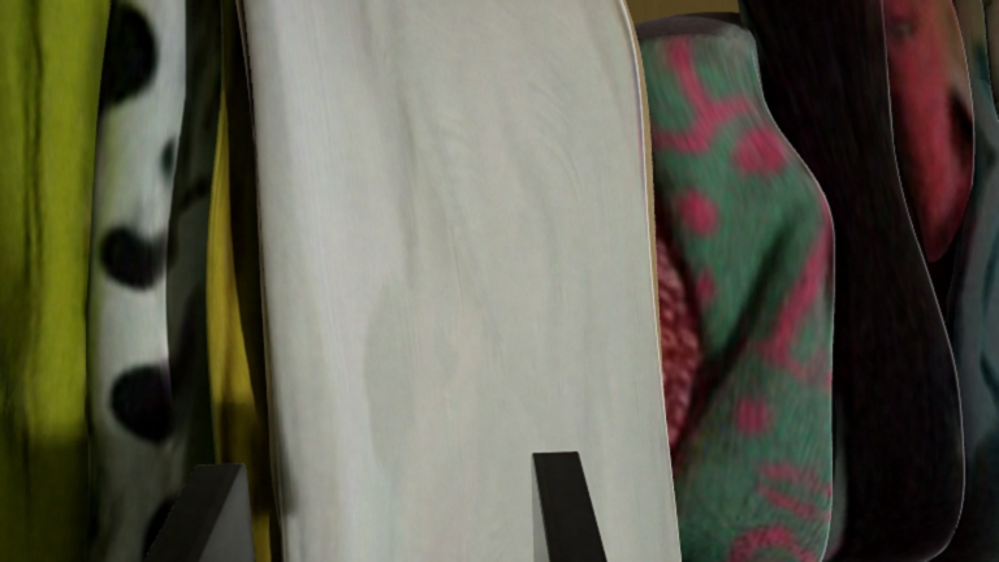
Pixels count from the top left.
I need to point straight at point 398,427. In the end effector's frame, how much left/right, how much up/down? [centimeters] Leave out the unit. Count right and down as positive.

-0.5, 2.2

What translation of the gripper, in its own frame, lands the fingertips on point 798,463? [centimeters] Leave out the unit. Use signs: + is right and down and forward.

17.4, 16.1, 35.6

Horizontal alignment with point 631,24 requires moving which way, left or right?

right

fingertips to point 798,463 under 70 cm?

Yep.

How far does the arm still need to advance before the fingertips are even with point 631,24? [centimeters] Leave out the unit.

31.2

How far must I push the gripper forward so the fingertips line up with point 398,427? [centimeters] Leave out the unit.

8.3

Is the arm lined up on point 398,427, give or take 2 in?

Yep.

